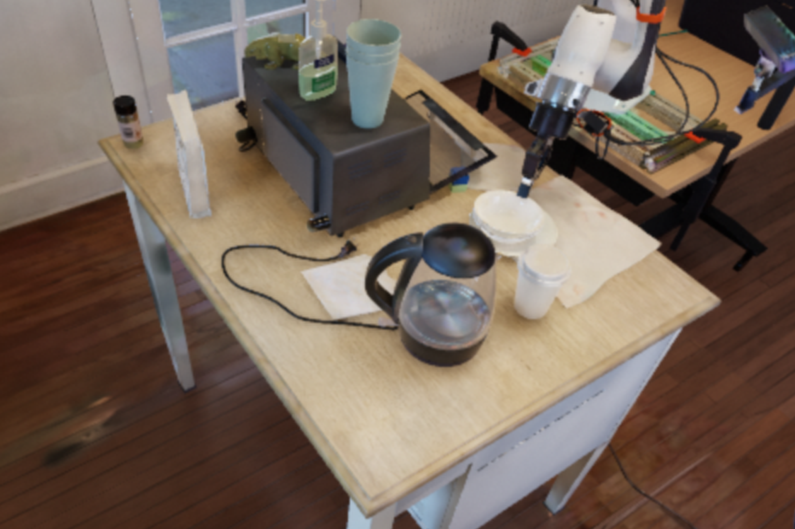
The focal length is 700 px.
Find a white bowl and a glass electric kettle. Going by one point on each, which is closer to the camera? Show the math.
White bowl: pixel (521, 219), depth: about 139.0 cm
Glass electric kettle: pixel (451, 299), depth: about 104.4 cm
Depths: 104.4 < 139.0
Answer: glass electric kettle
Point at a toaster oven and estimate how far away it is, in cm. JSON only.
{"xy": [359, 169], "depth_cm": 123.8}
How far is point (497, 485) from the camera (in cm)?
137.8
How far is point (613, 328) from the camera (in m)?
1.238
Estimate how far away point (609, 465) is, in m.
2.098
